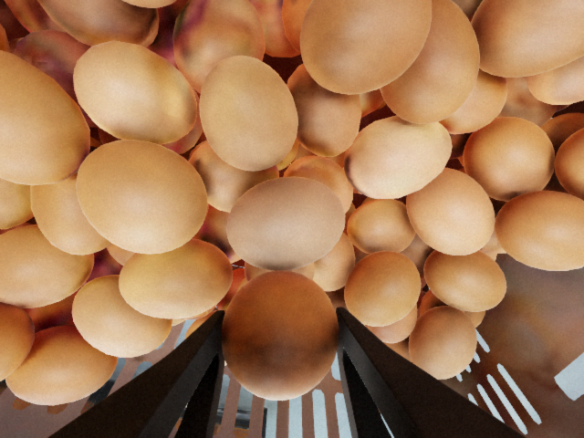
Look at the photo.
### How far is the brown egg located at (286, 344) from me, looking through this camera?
~7.9 cm

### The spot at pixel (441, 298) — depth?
~19.5 cm

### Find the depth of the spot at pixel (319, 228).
~11.3 cm

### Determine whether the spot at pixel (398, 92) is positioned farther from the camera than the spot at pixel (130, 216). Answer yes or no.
Yes

